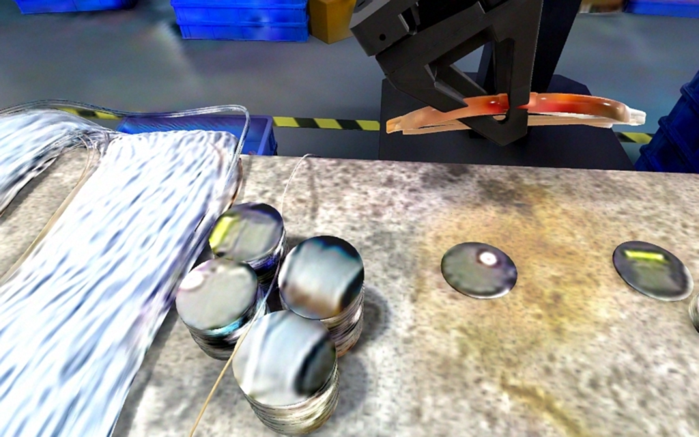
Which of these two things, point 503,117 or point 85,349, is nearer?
point 85,349

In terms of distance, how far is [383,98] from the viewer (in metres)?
1.159

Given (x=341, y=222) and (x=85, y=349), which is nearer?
(x=85, y=349)

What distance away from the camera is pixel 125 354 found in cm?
17.8

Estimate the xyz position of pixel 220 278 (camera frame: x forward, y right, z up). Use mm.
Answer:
(181, -58, -27)

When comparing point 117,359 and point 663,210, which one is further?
point 663,210

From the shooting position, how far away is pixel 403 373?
0.606ft

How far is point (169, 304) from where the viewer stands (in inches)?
7.94

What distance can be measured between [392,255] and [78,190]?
0.639 feet

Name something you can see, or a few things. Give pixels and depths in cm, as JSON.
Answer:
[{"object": "short cylinder", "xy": [213, 286], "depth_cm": 17.9}]

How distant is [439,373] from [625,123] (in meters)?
0.155

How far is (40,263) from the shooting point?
211 millimetres

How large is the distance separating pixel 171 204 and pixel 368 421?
0.521 ft

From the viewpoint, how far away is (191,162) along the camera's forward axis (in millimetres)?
264

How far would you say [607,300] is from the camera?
20.9 cm

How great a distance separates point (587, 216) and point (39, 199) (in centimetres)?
35.1

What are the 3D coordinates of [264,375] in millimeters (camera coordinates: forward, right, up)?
(144, -31, -56)

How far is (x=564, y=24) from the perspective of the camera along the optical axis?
2.650 feet
